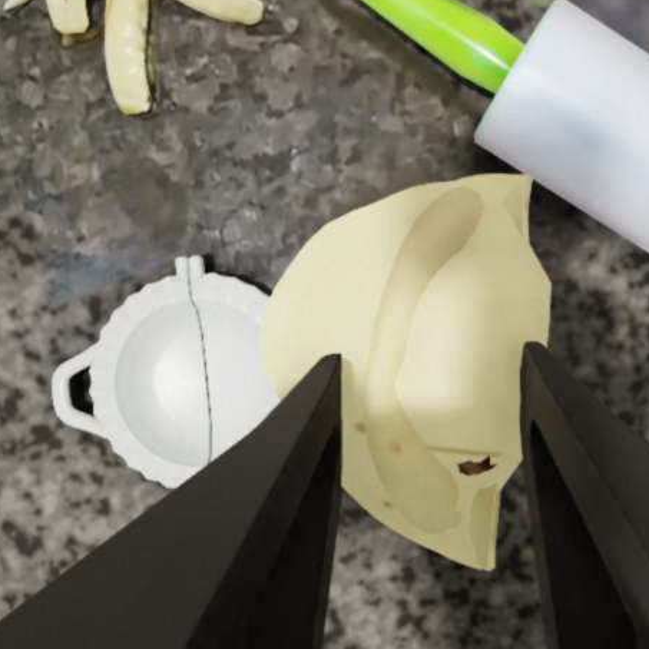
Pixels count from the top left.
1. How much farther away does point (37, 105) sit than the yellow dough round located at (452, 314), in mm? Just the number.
110
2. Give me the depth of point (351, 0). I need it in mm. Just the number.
203
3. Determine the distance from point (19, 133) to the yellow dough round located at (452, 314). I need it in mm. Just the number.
184
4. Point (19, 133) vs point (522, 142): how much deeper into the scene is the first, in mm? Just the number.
56
